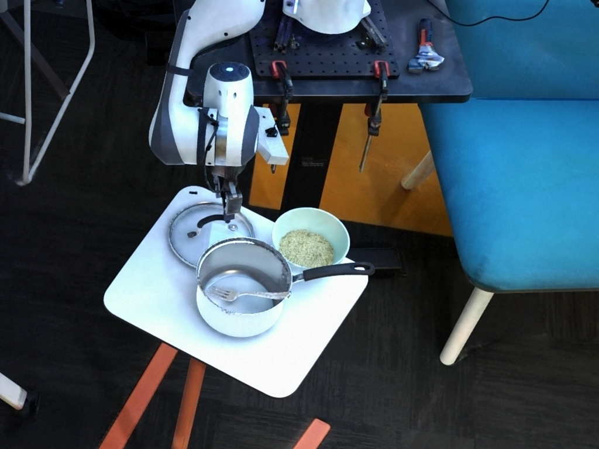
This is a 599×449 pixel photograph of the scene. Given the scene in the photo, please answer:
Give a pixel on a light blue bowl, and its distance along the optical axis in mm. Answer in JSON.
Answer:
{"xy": [330, 225], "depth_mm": 2447}

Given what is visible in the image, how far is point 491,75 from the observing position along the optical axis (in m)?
3.00

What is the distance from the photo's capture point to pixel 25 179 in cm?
321.8

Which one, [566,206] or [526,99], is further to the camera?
[526,99]

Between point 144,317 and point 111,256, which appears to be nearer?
point 144,317

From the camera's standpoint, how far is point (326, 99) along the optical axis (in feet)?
8.40

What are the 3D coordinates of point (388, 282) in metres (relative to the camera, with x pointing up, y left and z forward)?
(-0.149, -0.227, 3.235)

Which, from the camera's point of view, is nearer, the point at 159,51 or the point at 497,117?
the point at 497,117

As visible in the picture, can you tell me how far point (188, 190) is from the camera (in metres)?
2.52

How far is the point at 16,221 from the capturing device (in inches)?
125.50

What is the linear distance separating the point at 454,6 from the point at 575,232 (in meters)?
0.58

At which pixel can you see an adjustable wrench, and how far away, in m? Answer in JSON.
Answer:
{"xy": [424, 47], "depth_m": 2.661}

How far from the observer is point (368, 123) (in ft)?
8.61

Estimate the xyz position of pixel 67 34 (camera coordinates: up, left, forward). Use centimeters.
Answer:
(54.7, 66.7, 362.9)

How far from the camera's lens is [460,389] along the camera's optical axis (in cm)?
306.3

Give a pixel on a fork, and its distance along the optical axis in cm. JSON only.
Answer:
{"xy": [231, 297], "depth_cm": 234.2}

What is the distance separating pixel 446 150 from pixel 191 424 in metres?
0.92

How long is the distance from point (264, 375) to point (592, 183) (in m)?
1.06

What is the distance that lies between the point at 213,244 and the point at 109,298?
21.9cm

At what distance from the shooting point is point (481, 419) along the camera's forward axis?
118.84 inches
